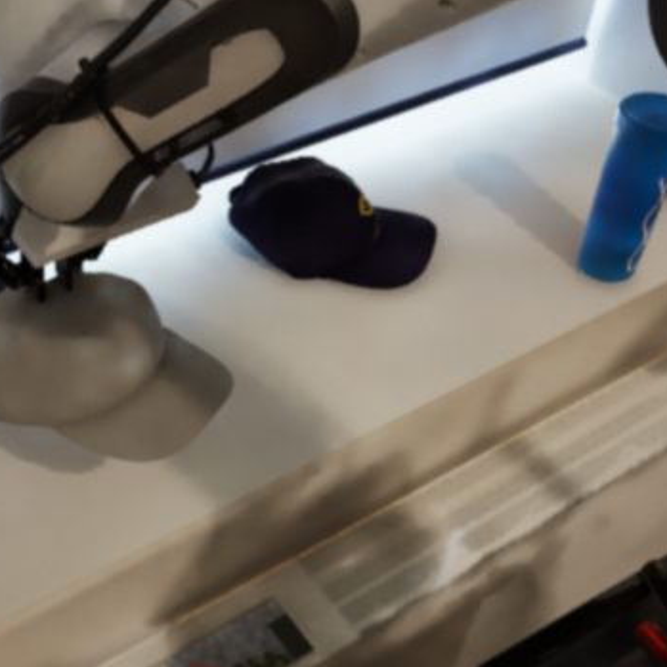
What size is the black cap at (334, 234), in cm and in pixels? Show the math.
True size ≈ 25.0 cm
Edges: (242, 182), (414, 279)
Apparent size = √((414 - 242)² + (279 - 182)²) = 197 px
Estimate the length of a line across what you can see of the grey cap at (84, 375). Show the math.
True size ≈ 15.7 cm
Edges: (65, 437), (116, 275)
Apparent size = √((116 - 65)² + (437 - 275)²) = 170 px
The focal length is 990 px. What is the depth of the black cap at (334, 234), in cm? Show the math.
Depth = focal length · true size / apparent size = 990 · 25.0 / 197 = 125.6 cm
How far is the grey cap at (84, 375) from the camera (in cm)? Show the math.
Depth = focal length · true size / apparent size = 990 · 15.7 / 170 = 91.4 cm
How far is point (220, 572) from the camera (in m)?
1.03
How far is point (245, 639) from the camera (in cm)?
102.4
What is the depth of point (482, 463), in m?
1.19
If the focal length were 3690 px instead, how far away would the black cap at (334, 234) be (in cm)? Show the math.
Depth = focal length · true size / apparent size = 3690 · 25.0 / 197 = 468.3 cm
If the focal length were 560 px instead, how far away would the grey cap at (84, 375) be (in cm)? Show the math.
Depth = focal length · true size / apparent size = 560 · 15.7 / 170 = 51.7 cm
